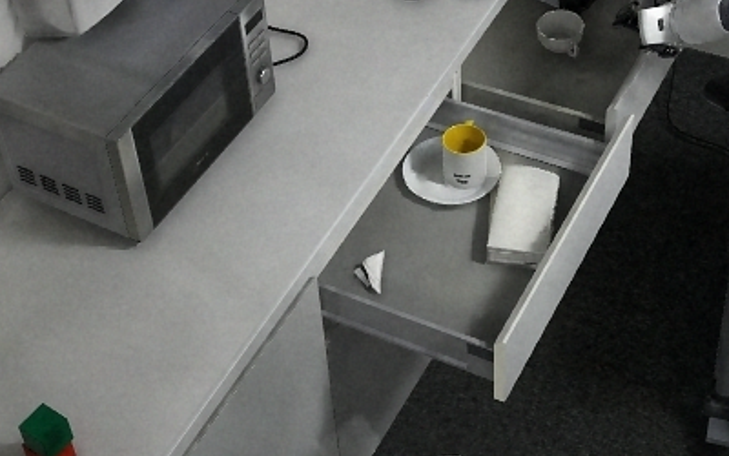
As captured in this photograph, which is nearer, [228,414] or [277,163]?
[228,414]

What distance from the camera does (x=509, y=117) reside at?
9.149ft

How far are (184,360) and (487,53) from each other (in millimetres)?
1111

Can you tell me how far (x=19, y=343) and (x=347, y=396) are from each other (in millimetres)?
720

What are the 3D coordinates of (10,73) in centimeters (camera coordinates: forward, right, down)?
(237.6, -59.9, -26.0)

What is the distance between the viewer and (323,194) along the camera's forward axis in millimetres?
2499

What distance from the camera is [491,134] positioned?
9.271 feet

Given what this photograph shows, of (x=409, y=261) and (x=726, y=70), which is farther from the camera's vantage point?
(x=726, y=70)

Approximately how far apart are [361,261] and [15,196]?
64.3cm

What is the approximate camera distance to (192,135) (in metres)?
2.447

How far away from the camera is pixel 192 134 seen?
8.020ft

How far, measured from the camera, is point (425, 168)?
280.0 centimetres

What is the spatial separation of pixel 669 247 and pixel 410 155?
102.0 cm

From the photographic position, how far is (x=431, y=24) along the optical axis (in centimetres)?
280.0

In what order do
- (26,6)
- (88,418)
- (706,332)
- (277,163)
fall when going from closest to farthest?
(88,418) → (26,6) → (277,163) → (706,332)

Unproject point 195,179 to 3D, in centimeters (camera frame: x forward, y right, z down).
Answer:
(250.9, -29.8, -8.5)

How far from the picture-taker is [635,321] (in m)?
3.409

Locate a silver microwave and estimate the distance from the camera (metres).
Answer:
(190,77), 2.377 metres
